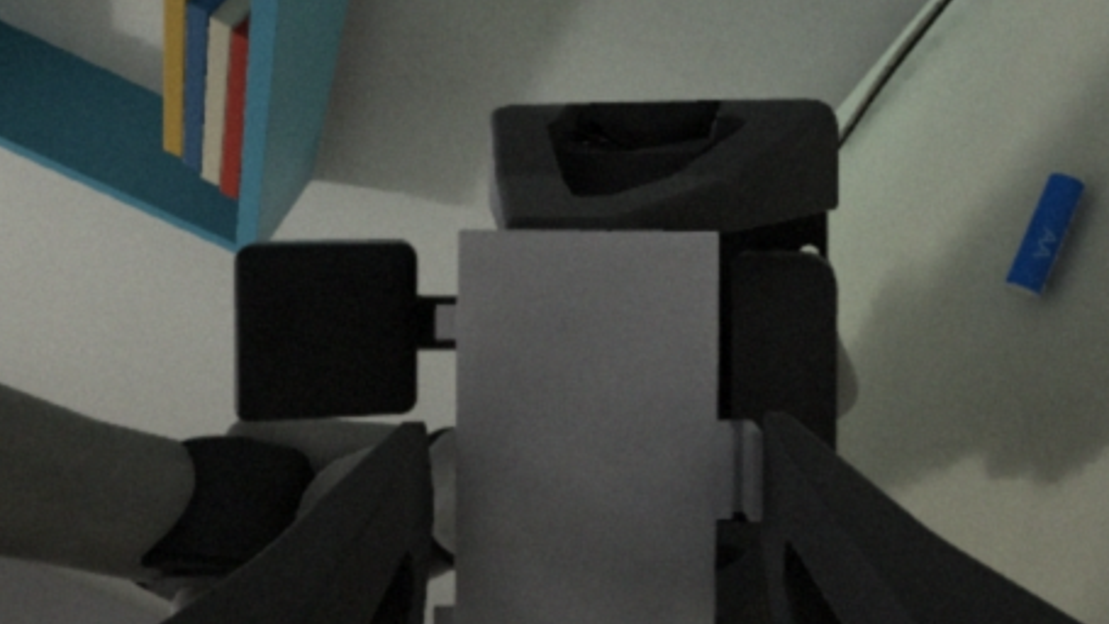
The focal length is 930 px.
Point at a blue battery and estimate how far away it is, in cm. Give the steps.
Location: (1046, 223)
Edges: (1021, 292), (1069, 175)
Size in the image = sqrt((1069 - 1021)^2 + (292 - 175)^2) = 126 px
Real size ≈ 5.1 cm
Distance = focal length * real size / size in the image = 930 * 5.1 / 126 = 37.6 cm
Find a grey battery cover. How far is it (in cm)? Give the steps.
Location: (639, 493)
Edges: (455, 455), (762, 457)
Size in the image = sqrt((762 - 455)^2 + (457 - 455)^2) = 307 px
Real size ≈ 3.6 cm
Distance = focal length * real size / size in the image = 930 * 3.6 / 307 = 10.9 cm
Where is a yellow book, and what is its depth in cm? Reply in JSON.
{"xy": [171, 86], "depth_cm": 75.7}
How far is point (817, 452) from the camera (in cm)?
9.7
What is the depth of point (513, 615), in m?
0.110
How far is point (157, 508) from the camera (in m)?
0.437
